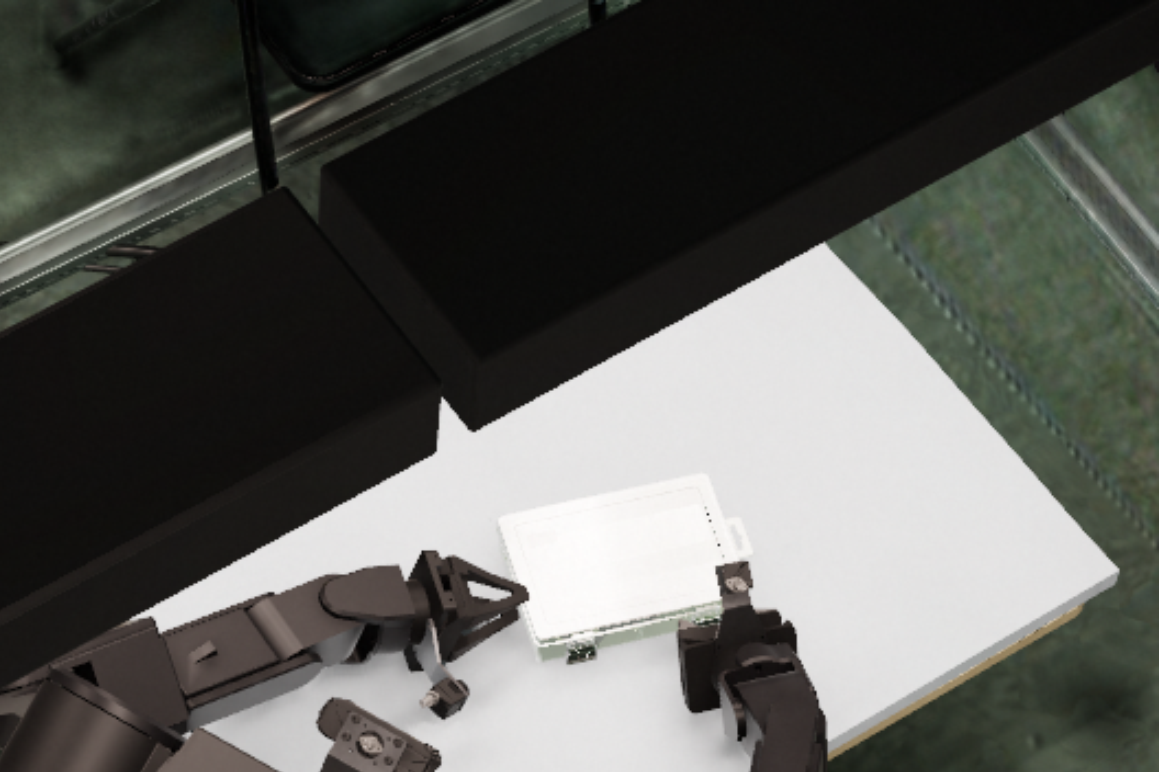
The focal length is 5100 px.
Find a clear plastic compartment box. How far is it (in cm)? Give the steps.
Pixel: (593, 582)
Endpoints: (529, 591), (750, 542)
Size in pixels = sqrt((750 - 529)^2 + (591 - 542)^2) = 226 px
Actual size: about 20.8 cm
Depth = focal length * actual size / size in pixels = 5100 * 20.8 / 226 = 469.4 cm
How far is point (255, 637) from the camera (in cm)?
433.2
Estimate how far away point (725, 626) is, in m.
4.379
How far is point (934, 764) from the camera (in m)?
5.186
